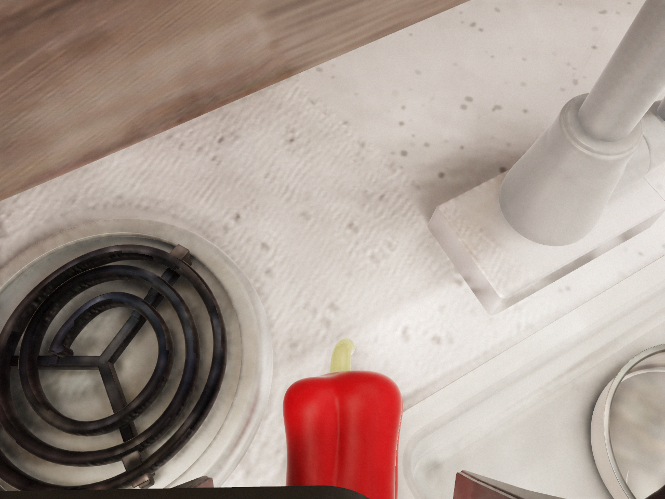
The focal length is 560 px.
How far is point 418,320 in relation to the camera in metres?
0.244

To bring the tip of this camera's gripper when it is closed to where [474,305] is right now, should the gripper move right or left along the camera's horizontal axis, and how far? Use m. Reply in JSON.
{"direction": "right", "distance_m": 0.062}

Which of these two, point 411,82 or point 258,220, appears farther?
point 411,82

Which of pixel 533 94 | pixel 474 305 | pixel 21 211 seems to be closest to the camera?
pixel 474 305

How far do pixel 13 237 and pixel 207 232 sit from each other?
0.295 ft

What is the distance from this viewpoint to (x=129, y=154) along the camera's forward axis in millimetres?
281

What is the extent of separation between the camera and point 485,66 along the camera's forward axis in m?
0.305

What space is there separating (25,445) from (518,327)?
7.86 inches

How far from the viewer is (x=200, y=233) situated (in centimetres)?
26.2

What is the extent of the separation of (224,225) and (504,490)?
7.16 inches

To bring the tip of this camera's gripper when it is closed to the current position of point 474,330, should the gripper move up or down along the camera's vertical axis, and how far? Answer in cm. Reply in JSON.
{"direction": "up", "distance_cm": 3.0}

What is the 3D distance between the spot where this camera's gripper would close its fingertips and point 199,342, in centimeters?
9.6

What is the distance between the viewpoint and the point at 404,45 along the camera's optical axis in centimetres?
31.1

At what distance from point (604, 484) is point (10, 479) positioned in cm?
26.1

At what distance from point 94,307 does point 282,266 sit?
0.080 m

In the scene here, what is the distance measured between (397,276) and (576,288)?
0.262ft

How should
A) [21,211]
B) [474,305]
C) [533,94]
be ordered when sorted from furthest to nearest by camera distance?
[533,94] → [21,211] → [474,305]

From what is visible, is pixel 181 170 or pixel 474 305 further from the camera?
pixel 181 170

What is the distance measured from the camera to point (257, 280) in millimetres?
252

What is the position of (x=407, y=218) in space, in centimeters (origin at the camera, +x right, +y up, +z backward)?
(3.5, 1.5, -26.5)

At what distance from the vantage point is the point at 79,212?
26.7cm

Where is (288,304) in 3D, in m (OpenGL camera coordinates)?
(-0.019, -0.024, -0.248)

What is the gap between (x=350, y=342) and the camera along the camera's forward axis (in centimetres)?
21.9

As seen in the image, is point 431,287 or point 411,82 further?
point 411,82

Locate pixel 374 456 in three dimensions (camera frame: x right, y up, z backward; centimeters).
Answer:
(1.4, -6.7, -18.4)

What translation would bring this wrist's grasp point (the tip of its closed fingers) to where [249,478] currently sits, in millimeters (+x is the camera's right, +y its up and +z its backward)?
(-33, -24, -64)

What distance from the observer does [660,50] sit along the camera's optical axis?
15.5 cm
